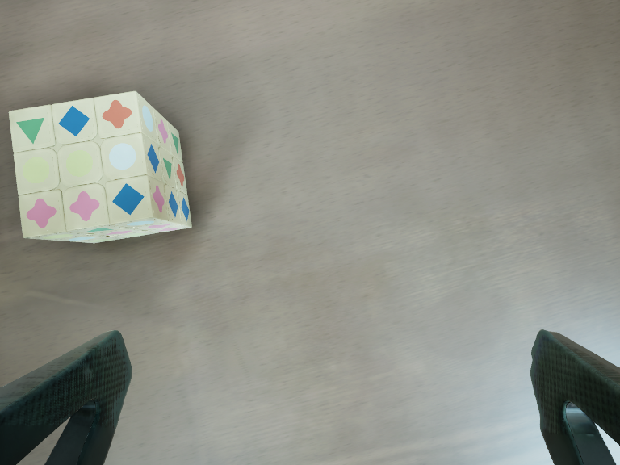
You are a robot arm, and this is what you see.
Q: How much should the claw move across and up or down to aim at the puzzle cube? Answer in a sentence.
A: I'd say 97 mm to the left and 24 mm up.
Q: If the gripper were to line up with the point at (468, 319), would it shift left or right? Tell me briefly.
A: My answer: right.
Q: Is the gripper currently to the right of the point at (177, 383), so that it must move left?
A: yes
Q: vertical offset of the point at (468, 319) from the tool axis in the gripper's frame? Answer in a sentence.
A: The gripper's vertical error to the point at (468, 319), expressed in its own frame, is 74 mm down.
